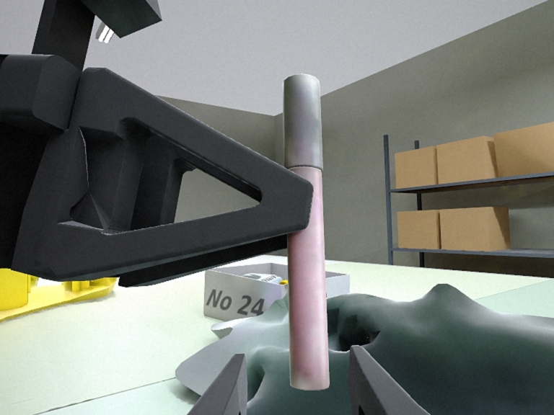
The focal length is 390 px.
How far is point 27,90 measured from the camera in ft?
0.35

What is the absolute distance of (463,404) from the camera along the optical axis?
43.7cm

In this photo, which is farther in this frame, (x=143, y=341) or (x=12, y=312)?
(x=12, y=312)

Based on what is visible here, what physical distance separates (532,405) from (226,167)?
18.85 inches

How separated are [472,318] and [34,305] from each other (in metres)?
1.32

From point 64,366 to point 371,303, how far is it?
1.976ft

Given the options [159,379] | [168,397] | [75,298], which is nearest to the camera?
[168,397]

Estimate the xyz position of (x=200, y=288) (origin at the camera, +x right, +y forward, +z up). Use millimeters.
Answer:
(-331, 1671, -350)

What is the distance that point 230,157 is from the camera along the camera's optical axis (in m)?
0.12

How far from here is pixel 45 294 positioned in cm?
139.9

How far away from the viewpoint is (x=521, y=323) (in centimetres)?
54.9

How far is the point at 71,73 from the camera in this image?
117 millimetres

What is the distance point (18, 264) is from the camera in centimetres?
11.5

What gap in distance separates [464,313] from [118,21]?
0.55 metres

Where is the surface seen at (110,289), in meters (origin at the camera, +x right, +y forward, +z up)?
(-0.687, 1.603, -0.341)

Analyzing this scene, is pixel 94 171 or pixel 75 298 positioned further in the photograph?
pixel 75 298

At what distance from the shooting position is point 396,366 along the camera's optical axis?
449mm
